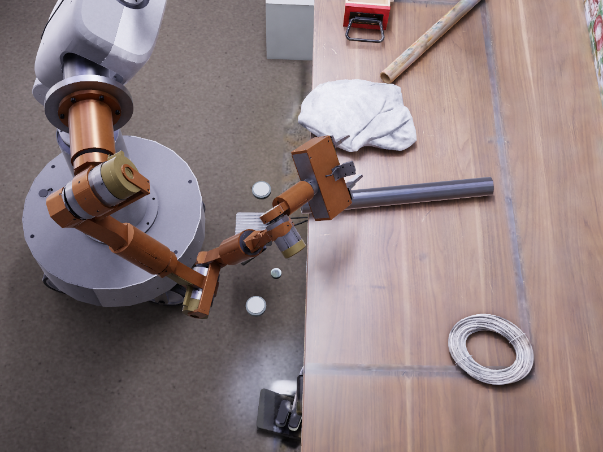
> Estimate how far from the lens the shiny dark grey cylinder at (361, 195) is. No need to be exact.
6 feet
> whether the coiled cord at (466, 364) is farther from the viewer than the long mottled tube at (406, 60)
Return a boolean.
False
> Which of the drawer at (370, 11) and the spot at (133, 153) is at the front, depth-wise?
The drawer at (370, 11)
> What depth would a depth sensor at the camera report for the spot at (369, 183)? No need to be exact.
6 feet
